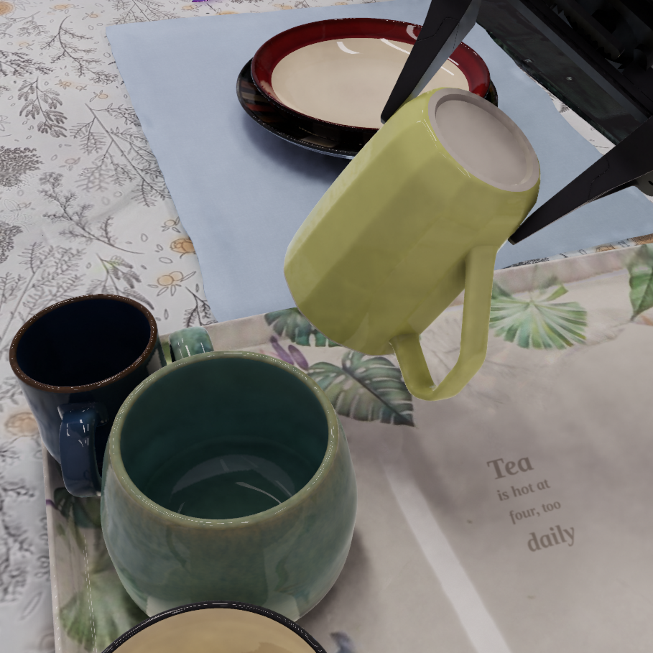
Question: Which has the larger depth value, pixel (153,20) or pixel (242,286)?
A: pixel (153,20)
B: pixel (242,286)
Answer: A: pixel (153,20)

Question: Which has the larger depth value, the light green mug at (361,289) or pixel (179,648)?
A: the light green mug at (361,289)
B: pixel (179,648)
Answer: A: the light green mug at (361,289)

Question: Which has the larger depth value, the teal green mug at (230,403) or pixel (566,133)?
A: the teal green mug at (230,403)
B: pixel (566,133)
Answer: B: pixel (566,133)

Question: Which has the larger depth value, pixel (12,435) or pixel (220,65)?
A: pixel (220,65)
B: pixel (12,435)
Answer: A: pixel (220,65)

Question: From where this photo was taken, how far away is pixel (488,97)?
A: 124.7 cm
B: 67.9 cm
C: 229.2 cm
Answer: B: 67.9 cm

